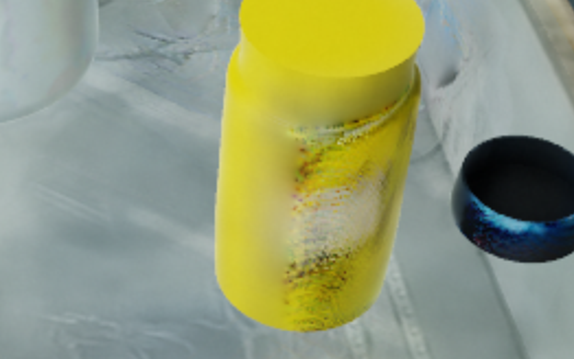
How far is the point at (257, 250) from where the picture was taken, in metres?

0.478

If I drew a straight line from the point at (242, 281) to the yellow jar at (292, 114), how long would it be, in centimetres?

7.4

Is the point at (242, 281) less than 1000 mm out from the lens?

Yes

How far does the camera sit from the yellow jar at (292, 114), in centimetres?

44.1

